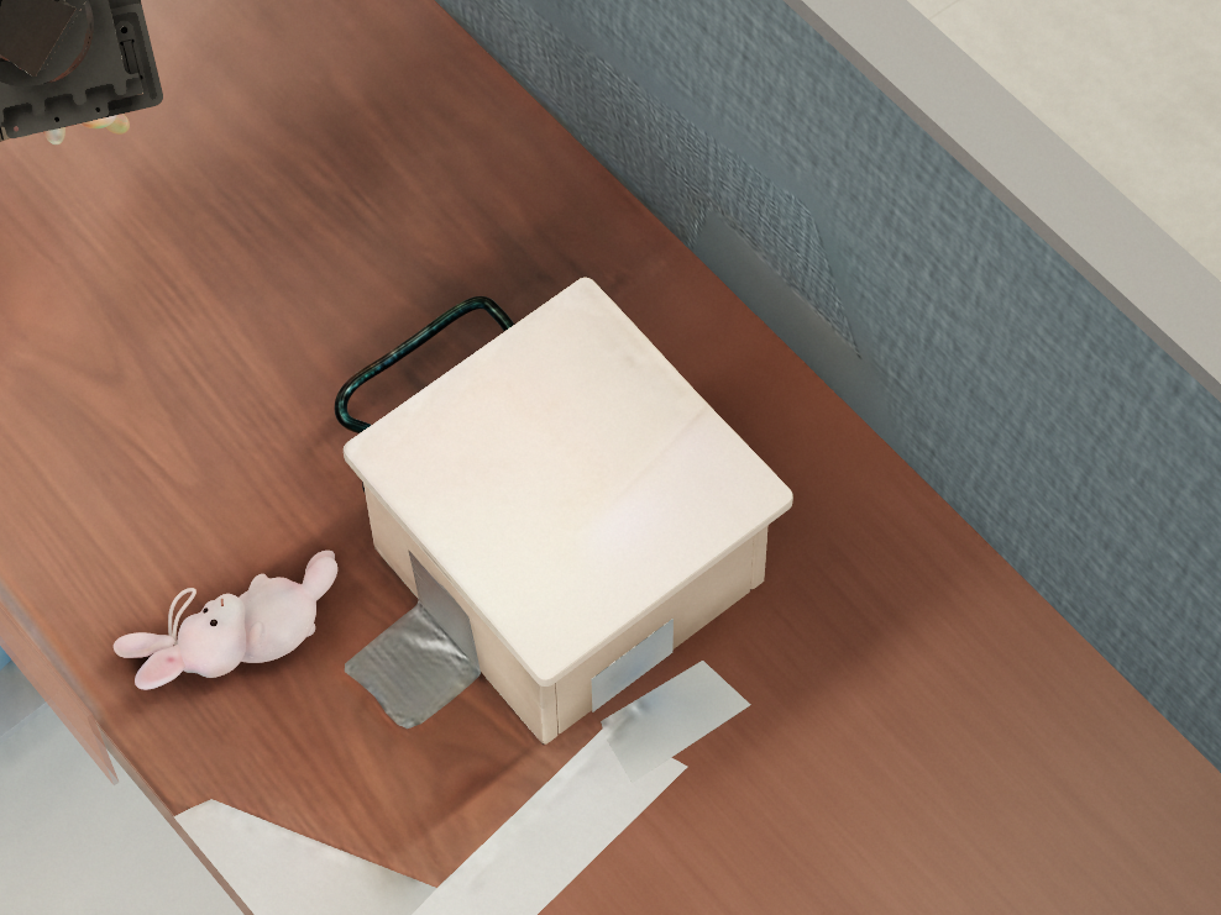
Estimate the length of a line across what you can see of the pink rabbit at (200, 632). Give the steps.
Actual size ≈ 9.9 cm
Opposite edges: (120, 655), (316, 601)
Apparent size = √((316 − 120)² + (655 − 601)²) = 203 px
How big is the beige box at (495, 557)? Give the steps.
Actual size ≈ 22.5 cm
Opposite edges: (344, 671), (705, 401)
Apparent size = √((705 − 344)² + (671 − 401)²) = 451 px
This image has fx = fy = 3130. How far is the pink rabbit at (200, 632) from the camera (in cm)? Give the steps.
Distance from the camera = focal length × actual size / apparent size = 3130 × 9.9 / 203 = 152.6 cm
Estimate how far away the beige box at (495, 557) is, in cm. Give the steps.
Distance from the camera = focal length × actual size / apparent size = 3130 × 22.5 / 451 = 156.2 cm
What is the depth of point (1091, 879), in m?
1.46
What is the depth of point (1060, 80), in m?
2.56
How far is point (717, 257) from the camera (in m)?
1.61
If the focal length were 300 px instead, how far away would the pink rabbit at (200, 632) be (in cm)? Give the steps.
Distance from the camera = focal length × actual size / apparent size = 300 × 9.9 / 203 = 14.6 cm
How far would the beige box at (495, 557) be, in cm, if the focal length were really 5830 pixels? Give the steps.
Distance from the camera = focal length × actual size / apparent size = 5830 × 22.5 / 451 = 290.9 cm
